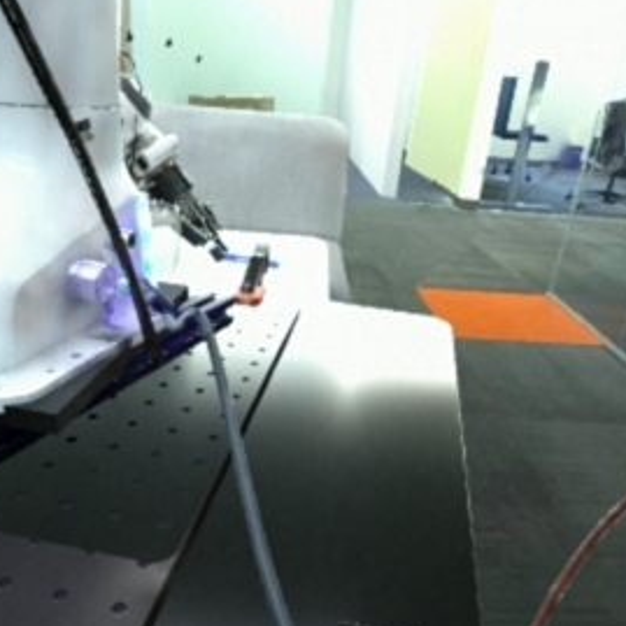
Distance of the spot at pixel (622, 410) relative to the spot at pixel (485, 371)? (Unit: m) Just the number.
0.45
Estimate how far from the lens the spot at pixel (603, 473) is. (Unit: m) Just the number.
1.67
How far away from the viewer does the spot at pixel (66, 212) sit? (Unit: m) Just the number.
0.35
camera to the spot at pixel (333, 161) distance pls
(Unit: m) Just the number.
1.97
What's the distance from my viewpoint to the spot at pixel (10, 73)? (Unit: m) Just the number.
0.34
Could you estimate how far the spot at pixel (622, 410) is from the camera? (Unit: m) Just the number.
2.01
